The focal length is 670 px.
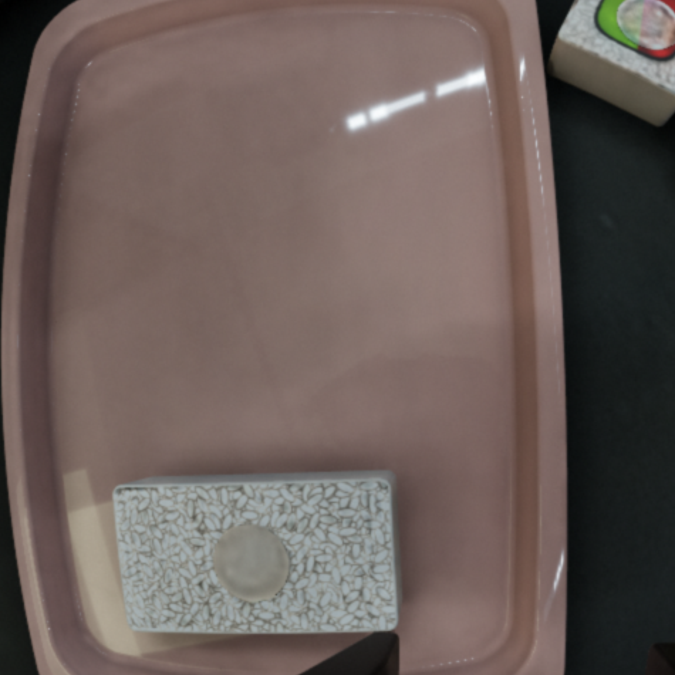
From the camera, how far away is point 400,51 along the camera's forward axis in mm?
180

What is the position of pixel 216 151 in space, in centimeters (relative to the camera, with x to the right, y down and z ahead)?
(-3.5, -5.3, 18.4)

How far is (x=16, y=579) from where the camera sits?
0.603ft

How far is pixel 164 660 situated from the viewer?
17.2 cm

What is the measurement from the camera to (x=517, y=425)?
0.163 metres

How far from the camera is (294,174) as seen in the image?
18.0 centimetres

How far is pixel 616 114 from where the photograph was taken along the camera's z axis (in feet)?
0.564

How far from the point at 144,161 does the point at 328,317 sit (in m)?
0.073

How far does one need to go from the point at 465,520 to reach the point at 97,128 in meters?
0.156

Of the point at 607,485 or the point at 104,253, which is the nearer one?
the point at 607,485

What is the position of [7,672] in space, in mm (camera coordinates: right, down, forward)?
(-113, 101, 182)

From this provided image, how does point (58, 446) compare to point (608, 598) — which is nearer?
point (608, 598)

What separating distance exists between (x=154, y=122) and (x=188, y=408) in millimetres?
84

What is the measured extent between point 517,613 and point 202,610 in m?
0.080

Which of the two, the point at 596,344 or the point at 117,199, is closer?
the point at 596,344

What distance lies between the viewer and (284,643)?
0.167 meters

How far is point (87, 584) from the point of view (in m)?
0.177
